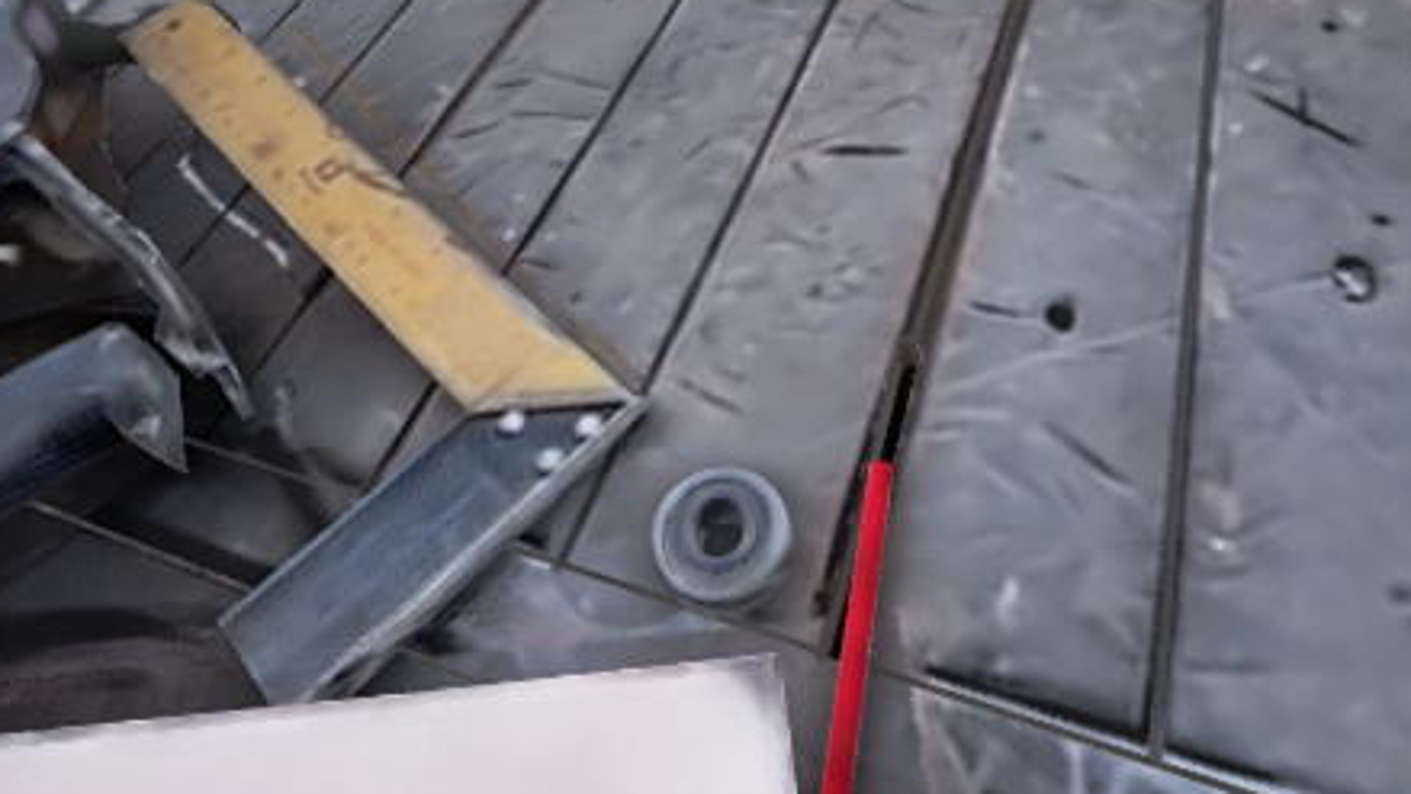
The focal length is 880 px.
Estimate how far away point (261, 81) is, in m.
0.36
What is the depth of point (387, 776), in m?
0.14
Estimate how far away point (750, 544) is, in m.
0.24
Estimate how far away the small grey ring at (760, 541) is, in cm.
23.5
